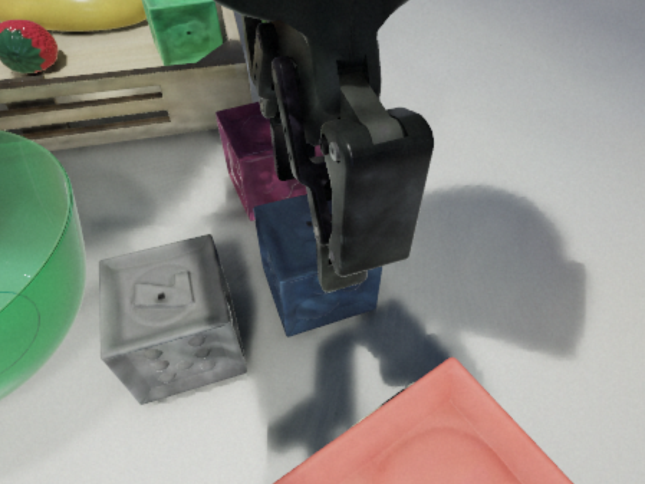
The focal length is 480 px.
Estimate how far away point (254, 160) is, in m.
0.288
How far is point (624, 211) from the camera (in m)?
0.341
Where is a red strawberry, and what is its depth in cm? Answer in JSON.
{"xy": [26, 38], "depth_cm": 39.3}
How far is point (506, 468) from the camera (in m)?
0.107
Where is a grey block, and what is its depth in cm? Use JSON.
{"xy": [173, 331], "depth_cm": 21.0}
